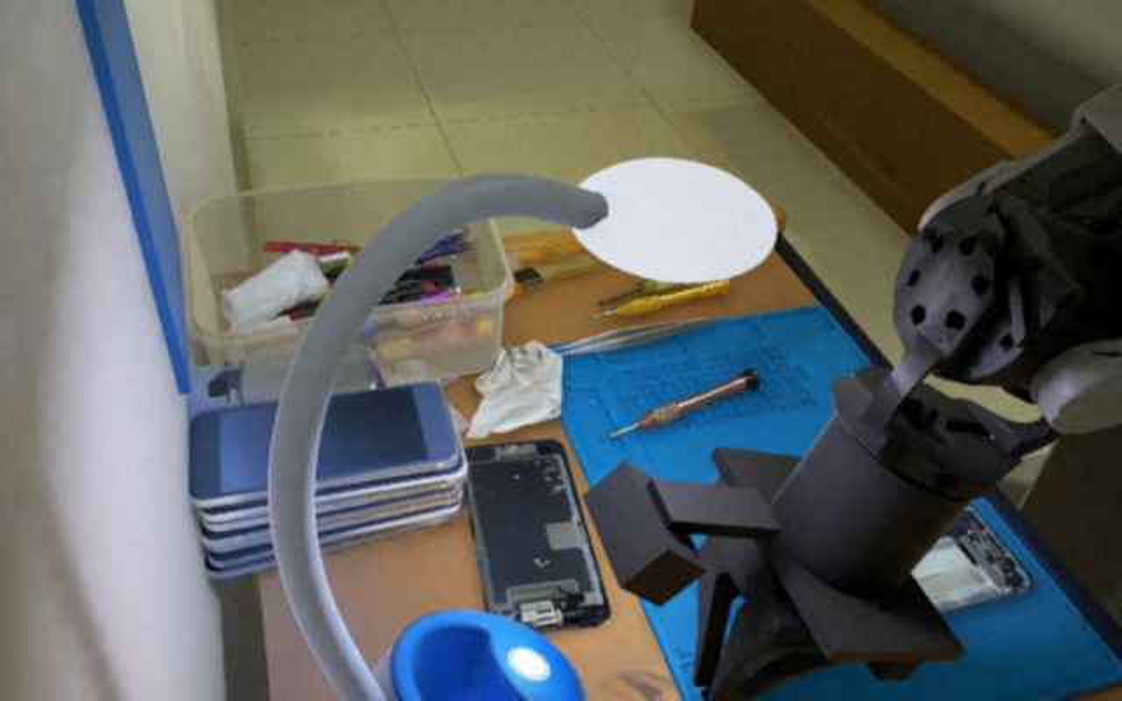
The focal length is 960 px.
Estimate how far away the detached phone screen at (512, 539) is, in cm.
55.1
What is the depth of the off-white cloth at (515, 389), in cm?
61.7
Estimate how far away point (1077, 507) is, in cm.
75.6
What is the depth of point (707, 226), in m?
0.279
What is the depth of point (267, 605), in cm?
49.5
